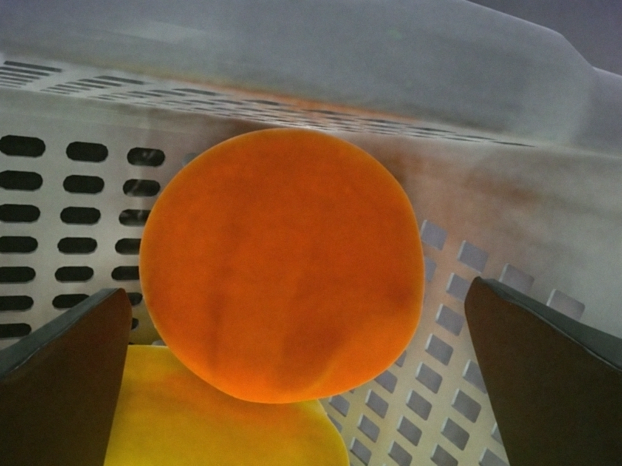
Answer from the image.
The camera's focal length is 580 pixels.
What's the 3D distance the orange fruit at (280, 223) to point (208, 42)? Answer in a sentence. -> My estimate is 0.071 m.
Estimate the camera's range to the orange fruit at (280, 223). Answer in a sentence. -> It's 0.127 m away.
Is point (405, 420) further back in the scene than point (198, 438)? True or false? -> true
